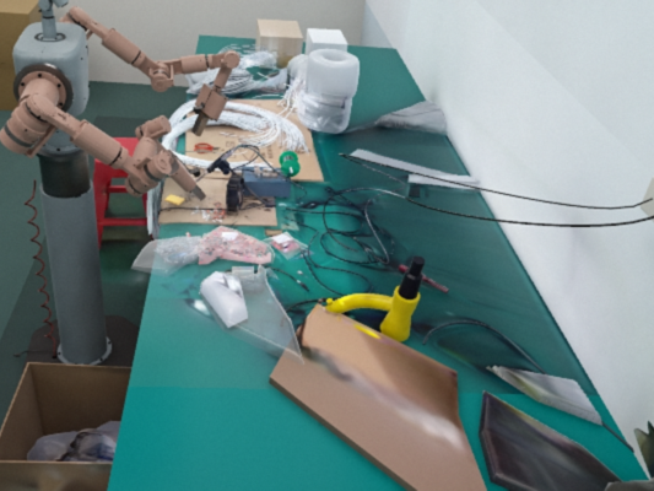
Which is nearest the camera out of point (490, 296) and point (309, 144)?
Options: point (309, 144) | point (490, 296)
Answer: point (490, 296)
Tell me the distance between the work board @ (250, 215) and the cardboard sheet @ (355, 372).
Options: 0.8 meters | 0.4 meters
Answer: 0.8 meters
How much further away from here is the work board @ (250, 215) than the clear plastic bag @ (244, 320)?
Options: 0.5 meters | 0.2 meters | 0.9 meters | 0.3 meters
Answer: 0.5 meters
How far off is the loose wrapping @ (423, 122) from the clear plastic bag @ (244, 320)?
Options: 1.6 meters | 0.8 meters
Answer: 1.6 meters
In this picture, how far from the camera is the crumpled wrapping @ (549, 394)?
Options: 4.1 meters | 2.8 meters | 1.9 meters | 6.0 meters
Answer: 1.9 meters
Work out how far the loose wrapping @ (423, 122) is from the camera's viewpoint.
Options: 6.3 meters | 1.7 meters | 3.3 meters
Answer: 3.3 meters
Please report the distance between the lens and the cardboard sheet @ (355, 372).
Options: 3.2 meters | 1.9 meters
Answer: 1.9 meters
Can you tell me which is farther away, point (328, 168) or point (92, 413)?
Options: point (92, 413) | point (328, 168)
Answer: point (328, 168)
